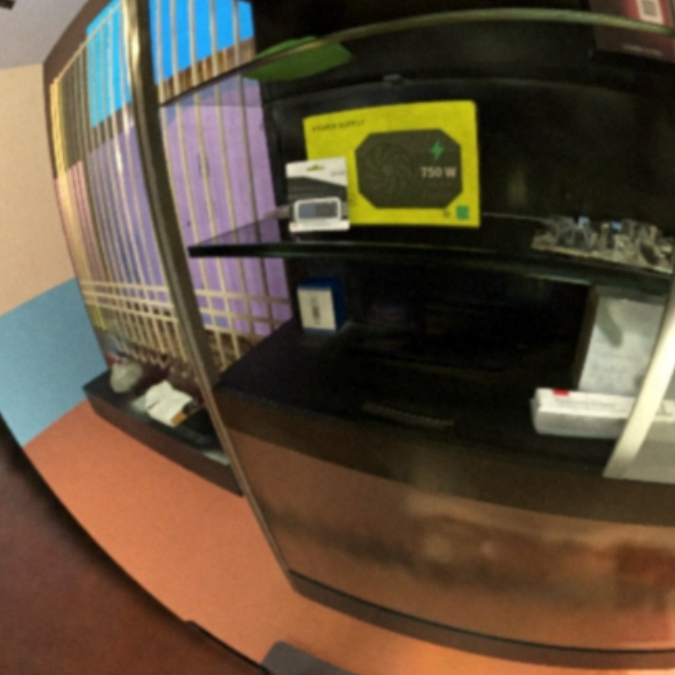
[request] What's the 3D distance the crumpled white paper at column 159, row 401 to the circuit board at column 591, row 240? Answer in inches. Round it. Just the number.
[reply] 76
[request] What's the 3D distance the white flash drive package at column 330, row 205 to the yellow power supply box at column 440, row 146? Answer in inches. Round it. Just the number.
[reply] 7
[request] What's the 3D distance the long white box at column 578, row 409 to the point at column 70, row 591? Answer in inches. Round it. Just the number.
[reply] 23
[request] What's the 3D distance the point at column 313, row 174 to the point at column 655, row 268? Answer in inches. Round it. Just the number.
[reply] 19
[request] What's the 3D distance the point at column 320, row 667 to the point at column 148, row 634? Answer in inches. Round it. Just the number.
[reply] 41
